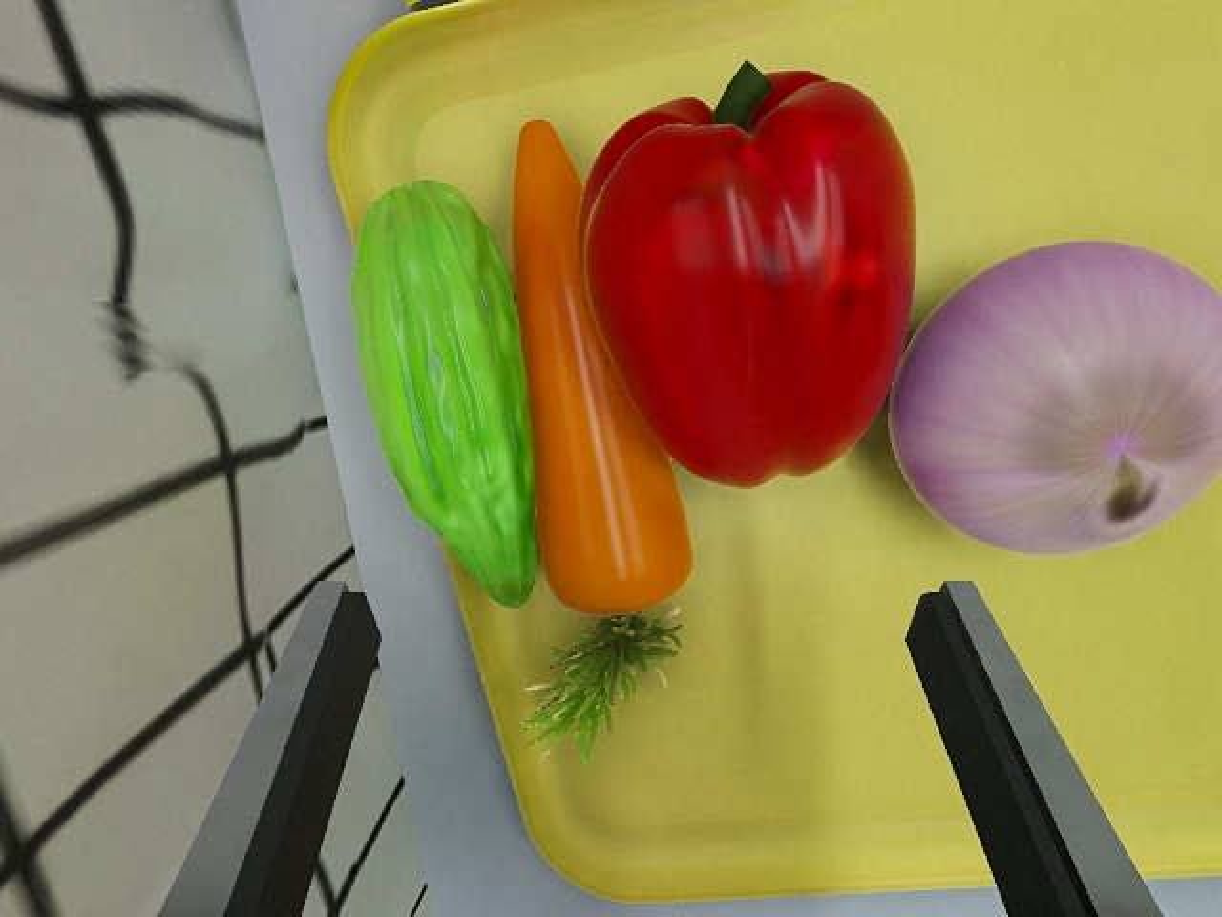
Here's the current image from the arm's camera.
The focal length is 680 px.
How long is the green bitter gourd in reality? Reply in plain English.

The object referred to as the green bitter gourd is roughly 11.1 centimeters long.

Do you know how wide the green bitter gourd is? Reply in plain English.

The real width of the green bitter gourd is roughly 4.4 centimeters.

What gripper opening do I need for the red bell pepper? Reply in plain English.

The real width of the red bell pepper is roughly 7.4 centimeters.

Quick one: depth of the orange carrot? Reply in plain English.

The estimated depth of the orange carrot from the camera is 19.3 centimeters.

